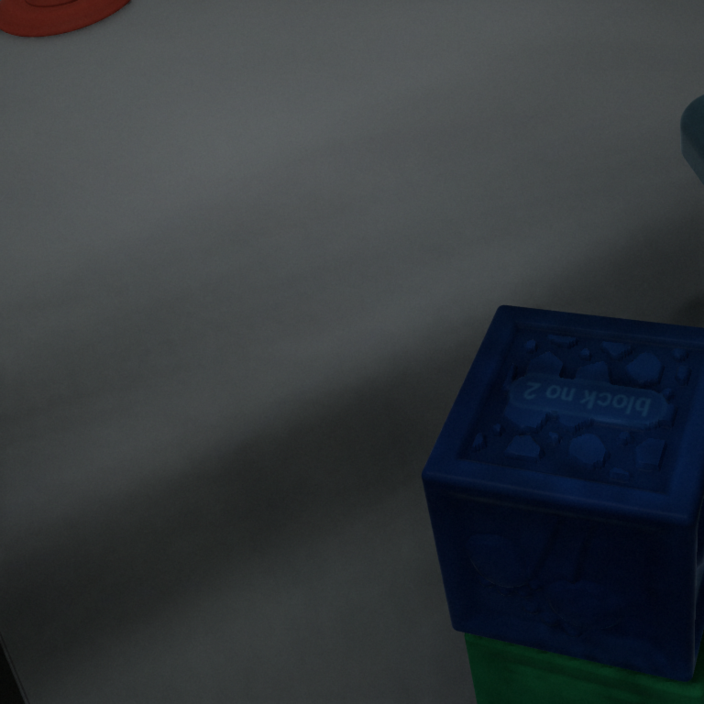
Point (393, 402) is at a depth of 490 millimetres.
Point (540, 328) is at a depth of 272 millimetres.
The Euclidean distance from point (393, 402) to point (676, 362) measures 239 millimetres.
The range from the camera to point (676, 362) is 257 millimetres.
Seen from the camera, point (259, 240) lies at a depth of 584 millimetres.
The extra depth of point (248, 167) over point (69, 383) is 98 millimetres.
Between point (490, 148) and point (259, 240), the distance is 123 millimetres.
